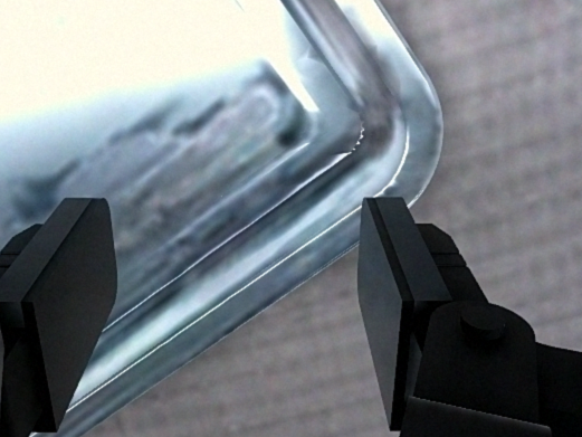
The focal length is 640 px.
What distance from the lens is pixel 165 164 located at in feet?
0.686

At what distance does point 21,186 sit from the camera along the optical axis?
0.208 meters

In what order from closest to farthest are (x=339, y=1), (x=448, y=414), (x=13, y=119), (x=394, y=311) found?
(x=448, y=414), (x=394, y=311), (x=339, y=1), (x=13, y=119)

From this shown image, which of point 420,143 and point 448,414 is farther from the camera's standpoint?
point 420,143

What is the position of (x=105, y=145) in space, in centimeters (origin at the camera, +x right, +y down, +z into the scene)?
(-6.0, -2.4, 20.6)

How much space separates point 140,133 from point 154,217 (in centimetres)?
2.9

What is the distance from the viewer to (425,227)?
11.2 cm

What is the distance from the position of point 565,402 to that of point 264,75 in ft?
0.495

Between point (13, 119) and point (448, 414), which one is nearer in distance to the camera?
point (448, 414)

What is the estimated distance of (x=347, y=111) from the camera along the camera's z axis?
208 millimetres

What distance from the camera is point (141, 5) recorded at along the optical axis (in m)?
0.193

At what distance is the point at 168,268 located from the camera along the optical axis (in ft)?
0.726

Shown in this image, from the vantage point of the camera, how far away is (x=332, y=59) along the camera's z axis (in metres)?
0.201

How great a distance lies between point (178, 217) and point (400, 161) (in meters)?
0.076

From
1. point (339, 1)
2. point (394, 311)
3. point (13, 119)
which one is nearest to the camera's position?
point (394, 311)

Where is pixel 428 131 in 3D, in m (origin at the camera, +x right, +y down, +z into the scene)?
(0.042, -0.027, 0.194)

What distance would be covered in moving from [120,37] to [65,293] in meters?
0.124

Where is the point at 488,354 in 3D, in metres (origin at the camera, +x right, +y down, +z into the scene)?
(0.022, 0.015, 0.072)

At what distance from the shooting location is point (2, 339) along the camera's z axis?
0.266 ft

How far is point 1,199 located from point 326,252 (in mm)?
109

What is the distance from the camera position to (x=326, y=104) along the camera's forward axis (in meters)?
0.207

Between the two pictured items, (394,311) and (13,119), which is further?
(13,119)
